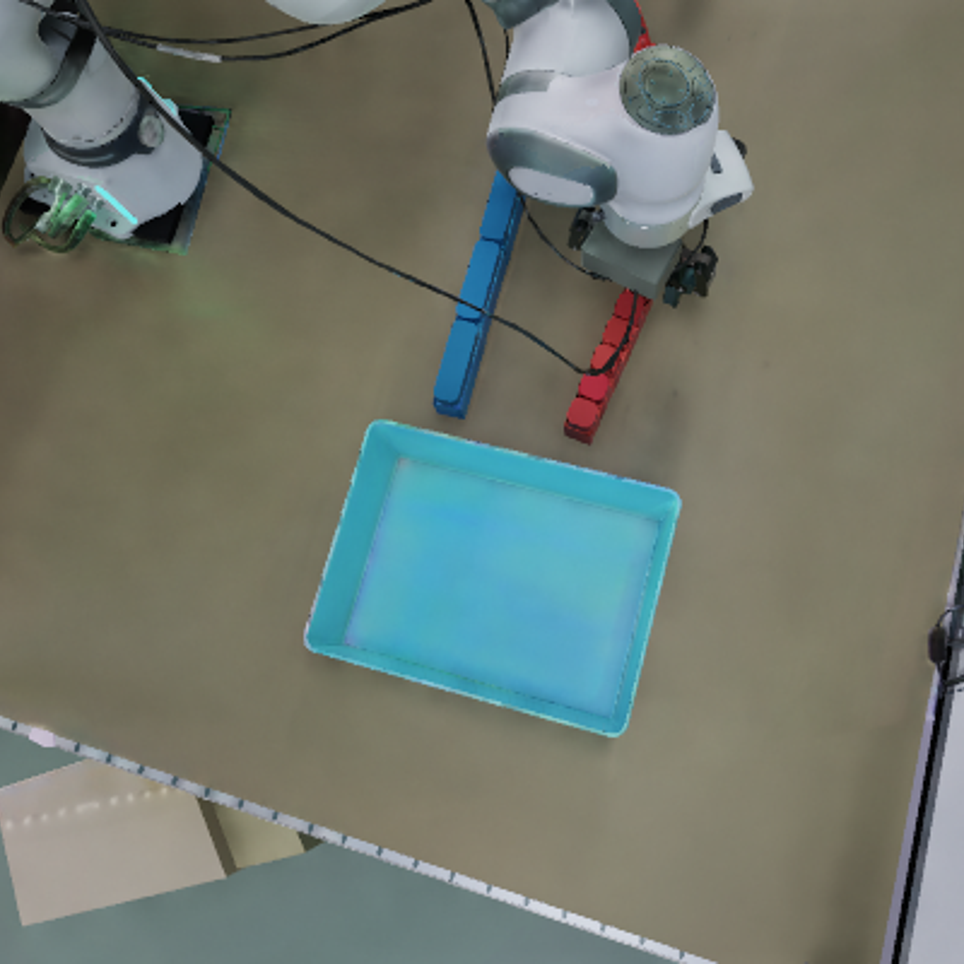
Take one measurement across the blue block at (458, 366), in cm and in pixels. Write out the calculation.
True size ≈ 10.2 cm
Opposite edges: (446, 413), (471, 323)
Size in the image = sqrt((471 - 446)^2 + (413 - 323)^2) = 93 px
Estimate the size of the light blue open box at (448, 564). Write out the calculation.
True size ≈ 33.3 cm
Opposite edges: (335, 536), (655, 616)
Size in the image = sqrt((655 - 335)^2 + (616 - 536)^2) = 330 px
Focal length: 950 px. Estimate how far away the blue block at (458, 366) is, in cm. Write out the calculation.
Depth = focal length * true size / size in the image = 950 * 10.2 / 93 = 104.2 cm
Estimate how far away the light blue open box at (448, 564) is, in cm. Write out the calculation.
Depth = focal length * true size / size in the image = 950 * 33.3 / 330 = 95.9 cm
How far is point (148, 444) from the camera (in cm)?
110.3
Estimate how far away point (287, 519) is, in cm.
106.5
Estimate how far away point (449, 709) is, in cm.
100.1
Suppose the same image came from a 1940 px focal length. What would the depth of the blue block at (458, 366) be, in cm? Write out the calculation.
Depth = focal length * true size / size in the image = 1940 * 10.2 / 93 = 212.8 cm
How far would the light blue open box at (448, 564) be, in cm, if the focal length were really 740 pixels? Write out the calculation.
Depth = focal length * true size / size in the image = 740 * 33.3 / 330 = 74.7 cm
